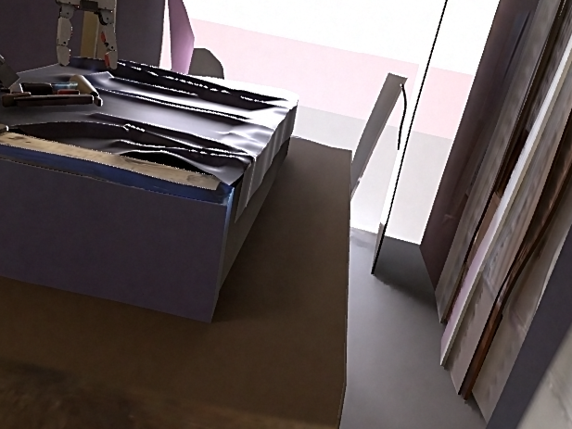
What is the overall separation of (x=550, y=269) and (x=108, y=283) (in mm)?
1441

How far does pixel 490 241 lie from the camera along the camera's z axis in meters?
1.835

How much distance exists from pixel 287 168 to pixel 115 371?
1075 millimetres

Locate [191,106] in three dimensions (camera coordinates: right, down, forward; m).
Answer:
(-0.279, -0.324, 1.311)

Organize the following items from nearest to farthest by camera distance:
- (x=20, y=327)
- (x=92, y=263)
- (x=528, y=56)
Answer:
(x=20, y=327) → (x=92, y=263) → (x=528, y=56)

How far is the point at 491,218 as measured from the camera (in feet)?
6.575

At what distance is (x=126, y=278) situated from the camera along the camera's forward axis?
839 mm

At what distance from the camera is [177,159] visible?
952mm

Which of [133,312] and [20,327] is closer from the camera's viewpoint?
[20,327]

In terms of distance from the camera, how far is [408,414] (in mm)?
1854

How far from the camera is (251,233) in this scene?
1180 millimetres

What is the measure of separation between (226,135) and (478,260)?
134.6cm

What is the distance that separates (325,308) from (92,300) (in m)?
0.454

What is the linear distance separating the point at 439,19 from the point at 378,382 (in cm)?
169.5

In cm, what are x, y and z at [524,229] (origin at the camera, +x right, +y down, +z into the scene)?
(87.2, 4.9, 164.5)

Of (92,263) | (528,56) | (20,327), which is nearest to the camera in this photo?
(20,327)

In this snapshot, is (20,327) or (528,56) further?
(528,56)

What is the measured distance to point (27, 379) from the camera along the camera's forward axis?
2.226ft

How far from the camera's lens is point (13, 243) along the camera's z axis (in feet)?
2.739

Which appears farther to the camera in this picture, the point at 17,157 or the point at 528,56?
the point at 528,56

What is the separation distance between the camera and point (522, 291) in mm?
1716

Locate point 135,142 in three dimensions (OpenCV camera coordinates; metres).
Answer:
(-0.325, -0.160, 0.970)

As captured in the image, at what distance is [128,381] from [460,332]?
1.715 metres
